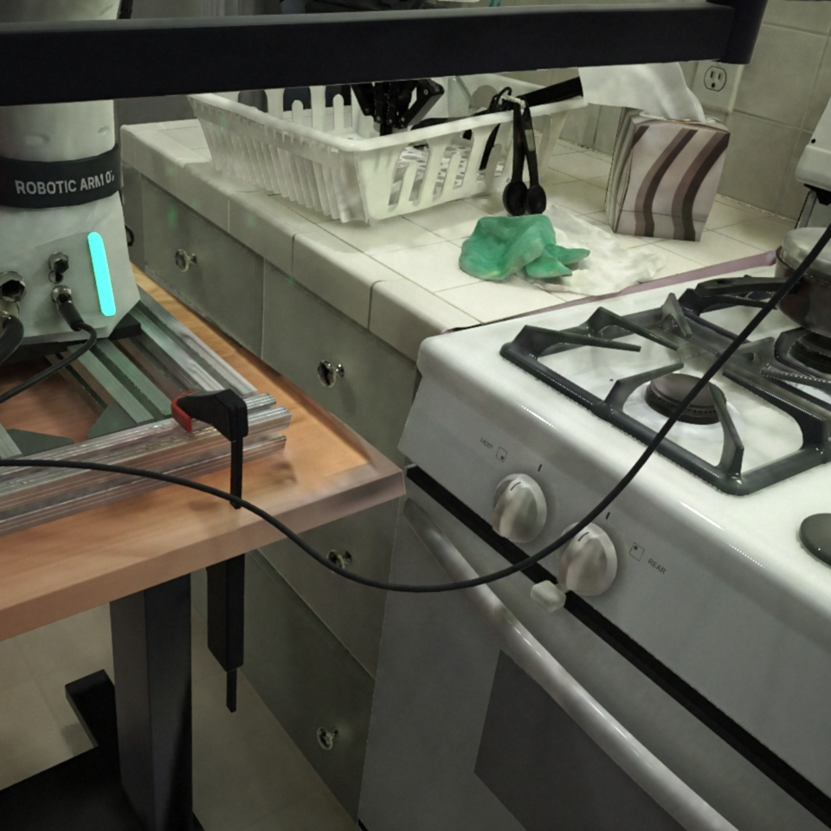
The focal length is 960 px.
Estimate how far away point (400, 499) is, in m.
0.93
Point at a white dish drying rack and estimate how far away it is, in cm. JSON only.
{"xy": [243, 143], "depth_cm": 116.1}
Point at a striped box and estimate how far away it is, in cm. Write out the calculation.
Location: (666, 192)
Opposite edges: (612, 159), (729, 139)
Size in pixels = √((729 − 612)² + (159 − 139)²) = 119 px
Physical size ≈ 14.2 cm
Distance from the camera = focal length × physical size ÷ size in pixels = 960 × 14.2 ÷ 119 = 114.6 cm
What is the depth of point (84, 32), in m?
0.29
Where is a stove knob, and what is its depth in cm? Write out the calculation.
Location: (524, 517)
Opposite edges: (519, 473), (519, 542)
Size in pixels = 542 − 473 = 69 px
Physical size ≈ 5.5 cm
Distance from the camera = focal length × physical size ÷ size in pixels = 960 × 5.5 ÷ 69 = 76.5 cm
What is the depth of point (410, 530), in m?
0.92
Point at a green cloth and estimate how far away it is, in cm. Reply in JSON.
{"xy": [517, 248], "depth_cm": 99.8}
